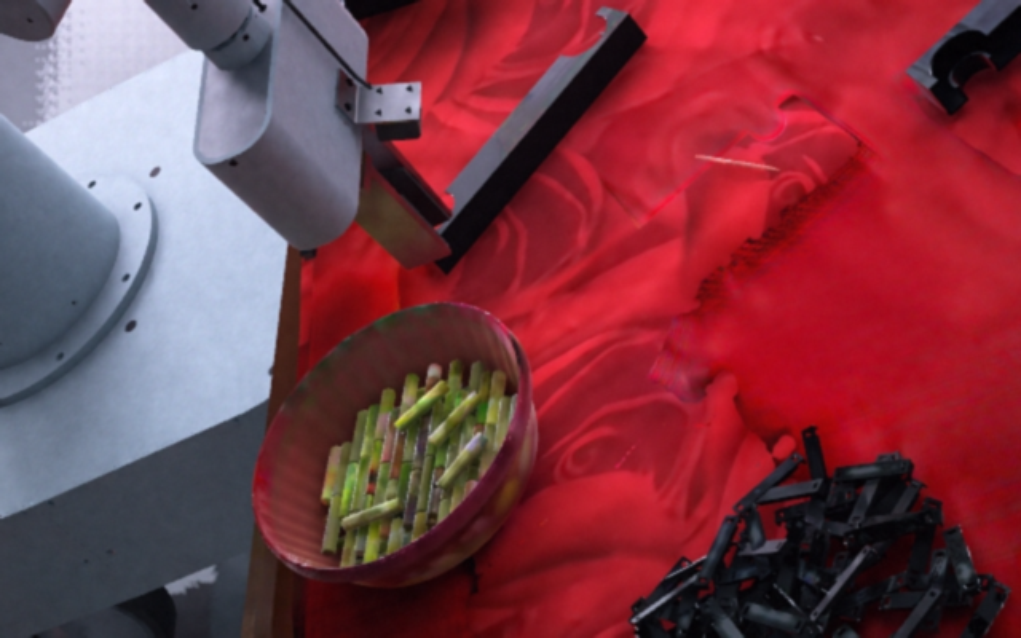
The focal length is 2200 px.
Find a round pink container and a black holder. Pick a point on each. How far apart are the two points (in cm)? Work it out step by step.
Round pink container: at (449, 338), depth ≈ 124.9 cm
Black holder: at (559, 98), depth ≈ 134.0 cm
Gap in the image plane ≈ 15.9 cm
Depth gap = 134.0 - 124.9 = 9.1 cm
Total distance = sqrt(gap in the image plane^2 + depth gap^2) = sqrt(15.9^2 + 9.1^2) = 18.3 cm
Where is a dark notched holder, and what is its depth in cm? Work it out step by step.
Pixel: (959, 61)
Edges: (953, 27), (991, 68)
Apparent size = sqrt((991 - 953)^2 + (68 - 27)^2) = 56 px
Physical size ≈ 3.0 cm
Depth = focal length * physical size / apparent size = 2200 * 3.0 / 56 = 117.9 cm
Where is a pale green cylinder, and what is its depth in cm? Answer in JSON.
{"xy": [378, 509], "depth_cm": 119.9}
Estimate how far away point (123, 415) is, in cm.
176.2
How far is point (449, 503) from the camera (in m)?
1.19
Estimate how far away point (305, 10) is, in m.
1.16
